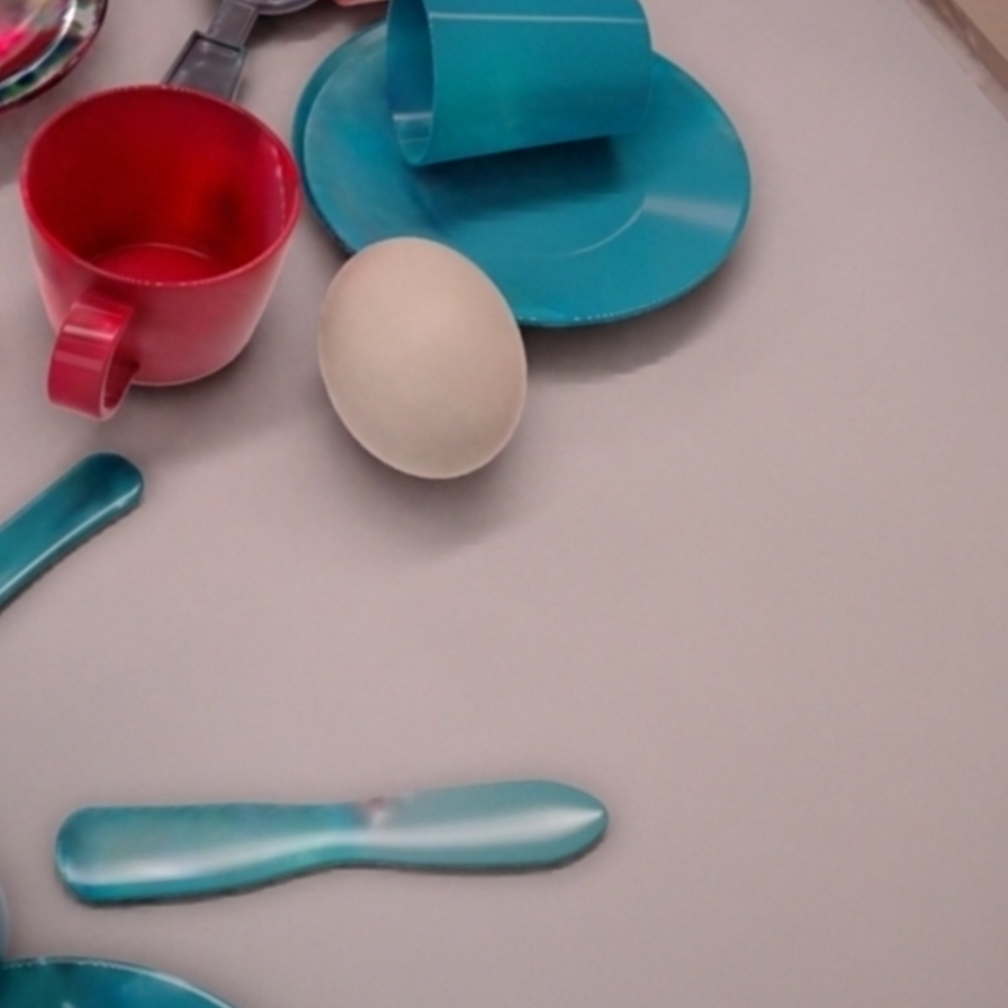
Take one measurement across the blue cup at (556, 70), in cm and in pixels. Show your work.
Physical size ≈ 6.4 cm
Endpoints: (386, 70), (652, 70)
Size in pixels = 652 − 386 = 266 px
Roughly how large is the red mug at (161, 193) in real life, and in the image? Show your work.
Physical size ≈ 6.4 cm
Endpoints: (147, 84), (186, 381)
Size in pixels = √((186 − 147)² + (381 − 84)²) = 300 px
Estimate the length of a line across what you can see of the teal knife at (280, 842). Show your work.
Physical size ≈ 10.4 cm
Endpoints: (56, 856), (608, 822)
Size in pixels = √((608 − 56)² + (856 − 822)²) = 553 px
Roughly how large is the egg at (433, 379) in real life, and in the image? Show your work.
Physical size ≈ 5.2 cm
Endpoints: (367, 247), (477, 467)
Size in pixels = √((477 − 367)² + (467 − 247)²) = 246 px
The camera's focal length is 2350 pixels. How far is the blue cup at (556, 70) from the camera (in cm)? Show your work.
Depth = focal length × physical size / size in pixels = 2350 × 6.4 / 266 = 56.5 cm
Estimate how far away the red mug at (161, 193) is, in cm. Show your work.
Depth = focal length × physical size / size in pixels = 2350 × 6.4 / 300 = 50.1 cm
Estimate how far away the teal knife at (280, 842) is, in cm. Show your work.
Depth = focal length × physical size / size in pixels = 2350 × 10.4 / 553 = 44.2 cm
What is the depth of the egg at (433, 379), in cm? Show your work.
Depth = focal length × physical size / size in pixels = 2350 × 5.2 / 246 = 49.7 cm
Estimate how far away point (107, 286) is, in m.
0.470
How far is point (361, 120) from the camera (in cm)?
55.0
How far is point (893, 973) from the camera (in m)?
0.442
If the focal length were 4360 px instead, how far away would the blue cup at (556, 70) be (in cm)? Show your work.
Depth = focal length × physical size / size in pixels = 4360 × 6.4 / 266 = 104.9 cm
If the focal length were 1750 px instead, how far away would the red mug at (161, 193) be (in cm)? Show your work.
Depth = focal length × physical size / size in pixels = 1750 × 6.4 / 300 = 37.3 cm
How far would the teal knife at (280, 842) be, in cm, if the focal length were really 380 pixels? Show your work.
Depth = focal length × physical size / size in pixels = 380 × 10.4 / 553 = 7.1 cm
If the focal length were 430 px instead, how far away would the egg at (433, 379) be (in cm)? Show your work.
Depth = focal length × physical size / size in pixels = 430 × 5.2 / 246 = 9.1 cm
